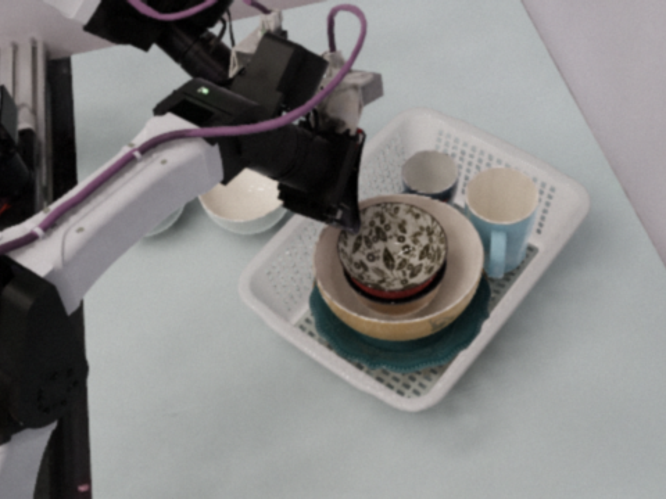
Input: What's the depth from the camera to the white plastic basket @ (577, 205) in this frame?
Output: It's about 94.0 centimetres away.
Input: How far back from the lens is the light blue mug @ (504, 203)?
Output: Somewhere near 100.0 centimetres.
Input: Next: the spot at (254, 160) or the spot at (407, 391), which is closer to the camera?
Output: The spot at (254, 160), by the look of it.
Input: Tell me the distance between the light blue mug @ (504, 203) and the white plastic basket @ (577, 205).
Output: About 9.4 centimetres, straight-line.
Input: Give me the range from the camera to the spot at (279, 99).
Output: Somewhere near 73.2 centimetres.
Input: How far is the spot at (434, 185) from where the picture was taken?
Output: Estimated at 105.7 centimetres.
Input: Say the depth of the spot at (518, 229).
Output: Roughly 92.4 centimetres from the viewpoint.
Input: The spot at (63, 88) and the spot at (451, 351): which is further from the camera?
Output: That would be the spot at (63, 88).
